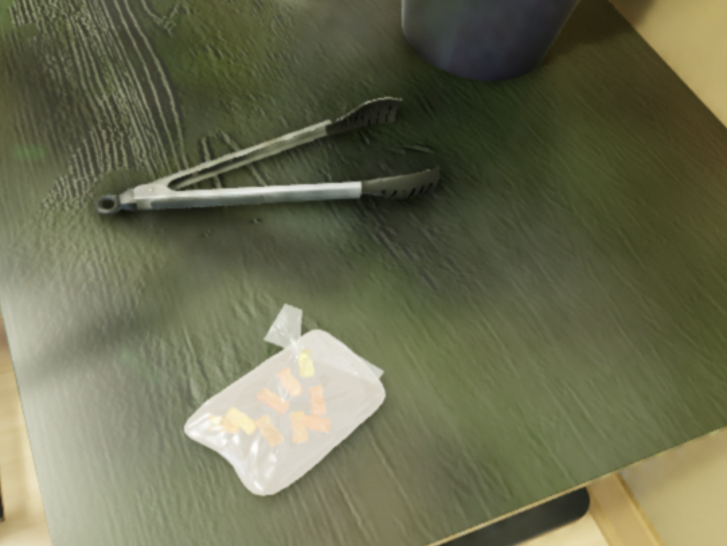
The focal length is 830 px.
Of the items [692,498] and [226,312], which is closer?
[226,312]

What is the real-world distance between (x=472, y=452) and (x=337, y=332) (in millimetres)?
153

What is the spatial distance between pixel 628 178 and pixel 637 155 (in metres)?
0.041

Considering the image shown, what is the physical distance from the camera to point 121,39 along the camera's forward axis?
3.008 feet

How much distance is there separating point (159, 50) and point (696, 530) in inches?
38.69

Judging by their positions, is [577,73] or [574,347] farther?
[577,73]

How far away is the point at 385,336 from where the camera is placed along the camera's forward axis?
0.730m

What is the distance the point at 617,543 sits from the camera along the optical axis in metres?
1.368

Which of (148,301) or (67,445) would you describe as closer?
(67,445)

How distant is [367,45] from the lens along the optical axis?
969mm

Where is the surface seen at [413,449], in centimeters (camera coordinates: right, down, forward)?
(4.0, 14.2, 66.9)

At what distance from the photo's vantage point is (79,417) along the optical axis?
645 millimetres

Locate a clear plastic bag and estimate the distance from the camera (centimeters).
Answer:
(237, 421), 63.9 centimeters

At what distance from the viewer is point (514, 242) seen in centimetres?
81.6

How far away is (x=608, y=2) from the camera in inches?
42.82

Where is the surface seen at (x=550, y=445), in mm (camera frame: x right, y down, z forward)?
(154, 142, 688)

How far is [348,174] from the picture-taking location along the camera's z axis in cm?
84.1

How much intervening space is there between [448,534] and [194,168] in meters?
0.407
